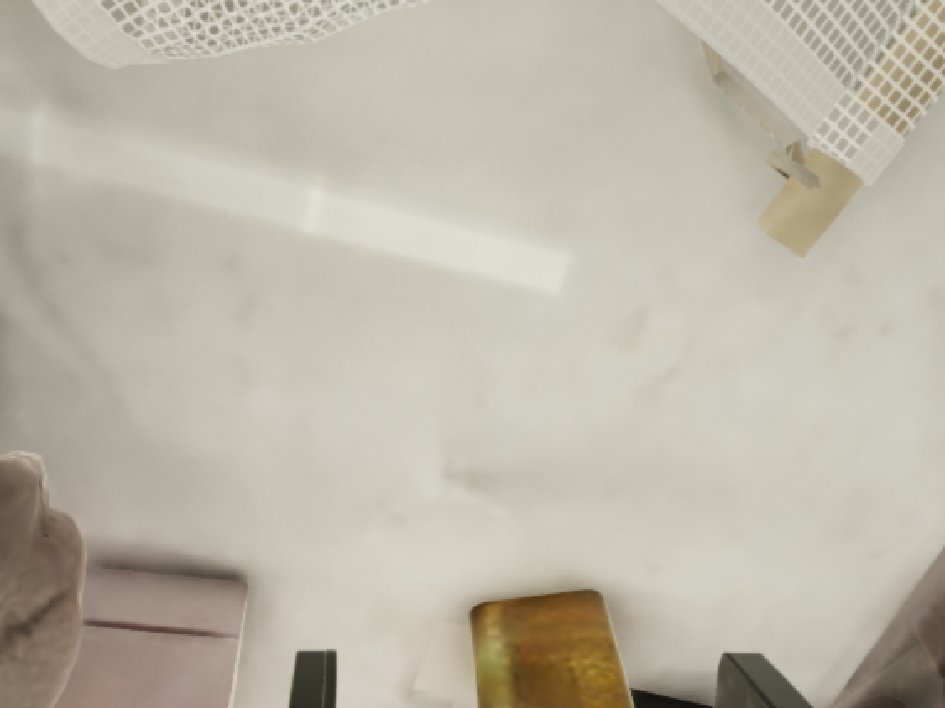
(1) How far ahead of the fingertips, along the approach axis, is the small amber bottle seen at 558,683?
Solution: The small amber bottle seen at 558,683: 8.2 centimeters.
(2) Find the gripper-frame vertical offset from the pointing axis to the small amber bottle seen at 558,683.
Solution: It's 4.0 centimeters down in the gripper's frame.
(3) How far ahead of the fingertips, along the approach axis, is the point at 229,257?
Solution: The point at 229,257: 7.4 centimeters.
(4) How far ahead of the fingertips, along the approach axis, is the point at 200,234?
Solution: The point at 200,234: 7.2 centimeters.
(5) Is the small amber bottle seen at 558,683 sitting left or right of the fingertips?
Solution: Easy: right.
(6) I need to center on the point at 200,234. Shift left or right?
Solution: I'm going with left.
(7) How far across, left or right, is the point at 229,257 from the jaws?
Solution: 5.8 centimeters left, approximately.
